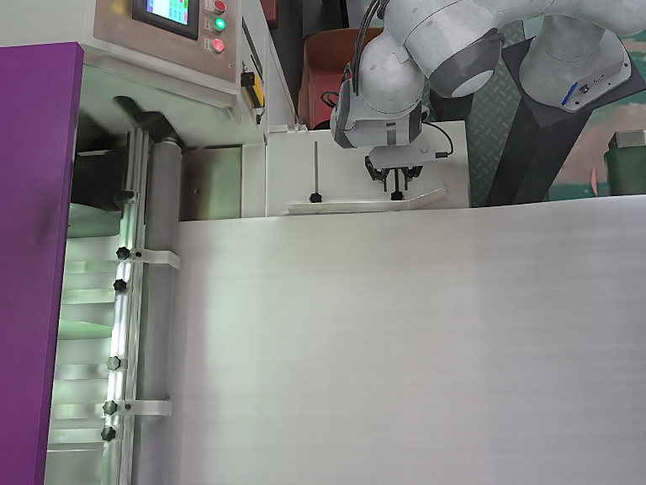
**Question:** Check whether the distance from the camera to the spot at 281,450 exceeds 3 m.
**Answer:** No.

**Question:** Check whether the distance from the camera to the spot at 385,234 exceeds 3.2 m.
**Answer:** No.

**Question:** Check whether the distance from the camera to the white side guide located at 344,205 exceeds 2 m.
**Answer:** No.

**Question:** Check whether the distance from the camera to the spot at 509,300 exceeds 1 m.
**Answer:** Yes.

